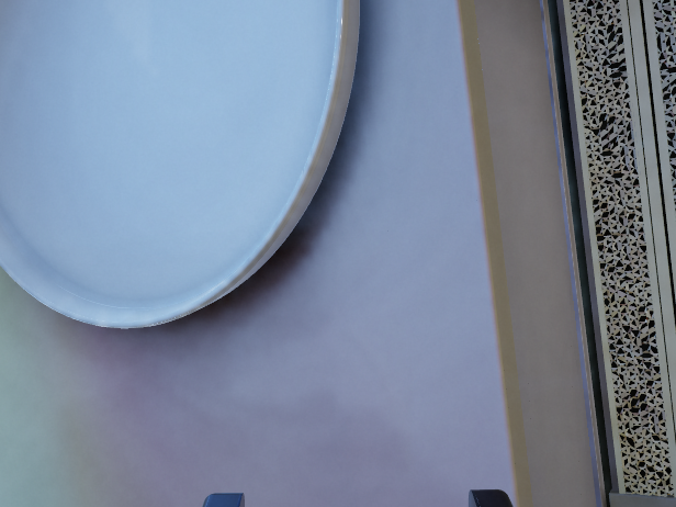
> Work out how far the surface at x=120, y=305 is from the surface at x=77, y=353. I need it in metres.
0.055
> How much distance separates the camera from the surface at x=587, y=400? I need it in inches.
16.3
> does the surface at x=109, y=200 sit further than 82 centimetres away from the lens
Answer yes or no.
no
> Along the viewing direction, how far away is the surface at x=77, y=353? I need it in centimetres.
38.6
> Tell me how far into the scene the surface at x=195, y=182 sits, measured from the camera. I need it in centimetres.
32.1
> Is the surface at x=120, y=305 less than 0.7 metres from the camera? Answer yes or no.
yes
